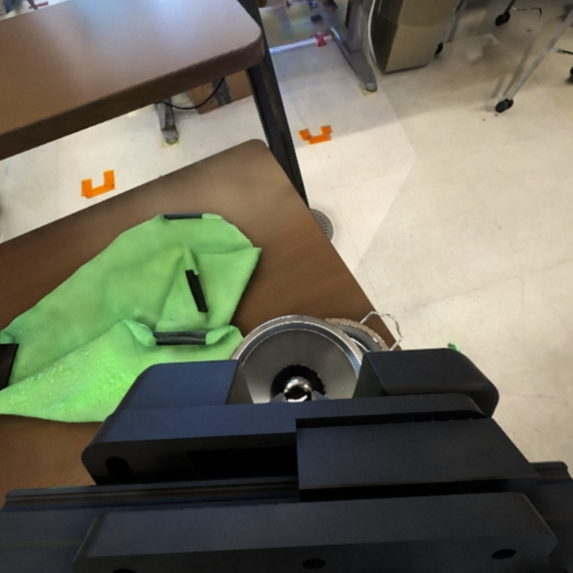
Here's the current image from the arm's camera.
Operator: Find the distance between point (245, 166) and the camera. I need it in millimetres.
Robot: I'd estimate 321 mm.
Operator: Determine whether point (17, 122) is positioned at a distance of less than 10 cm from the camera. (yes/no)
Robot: No
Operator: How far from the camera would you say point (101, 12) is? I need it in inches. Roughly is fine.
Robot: 9 in or so.
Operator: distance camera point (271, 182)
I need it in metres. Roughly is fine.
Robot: The depth is 0.31 m.
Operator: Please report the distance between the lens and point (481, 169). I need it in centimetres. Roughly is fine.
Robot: Depth: 115 cm.
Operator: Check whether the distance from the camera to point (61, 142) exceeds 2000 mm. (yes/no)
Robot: No
